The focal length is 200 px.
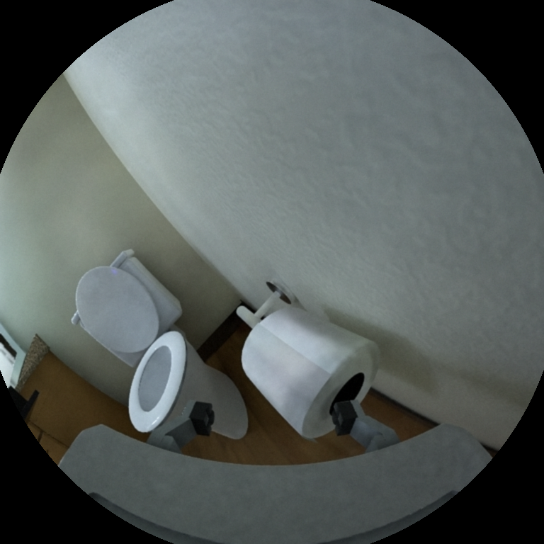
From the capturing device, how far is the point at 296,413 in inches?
4.76

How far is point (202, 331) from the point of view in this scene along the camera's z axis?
43.33 inches

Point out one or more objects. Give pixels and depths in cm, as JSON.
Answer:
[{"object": "toilet roll", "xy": [299, 348], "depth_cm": 15.1}]

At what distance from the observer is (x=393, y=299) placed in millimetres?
117

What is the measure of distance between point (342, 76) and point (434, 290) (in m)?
0.107

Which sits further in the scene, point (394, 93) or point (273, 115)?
point (273, 115)

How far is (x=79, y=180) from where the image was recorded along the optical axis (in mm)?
605

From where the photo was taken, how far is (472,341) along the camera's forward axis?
0.074 m

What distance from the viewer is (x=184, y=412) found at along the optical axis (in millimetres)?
89

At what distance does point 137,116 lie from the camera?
169mm

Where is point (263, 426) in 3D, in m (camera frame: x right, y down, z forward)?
(-0.034, 0.599, 0.608)

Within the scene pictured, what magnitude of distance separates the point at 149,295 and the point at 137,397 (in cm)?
41.6

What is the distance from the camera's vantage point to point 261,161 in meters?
0.110

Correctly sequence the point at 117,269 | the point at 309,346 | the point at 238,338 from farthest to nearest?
1. the point at 238,338
2. the point at 117,269
3. the point at 309,346

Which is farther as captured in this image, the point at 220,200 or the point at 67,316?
the point at 67,316

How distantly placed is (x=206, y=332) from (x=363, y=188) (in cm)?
119.5

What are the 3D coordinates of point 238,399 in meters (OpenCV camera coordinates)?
(-0.146, 0.555, 0.734)

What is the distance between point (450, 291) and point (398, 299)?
0.042 m
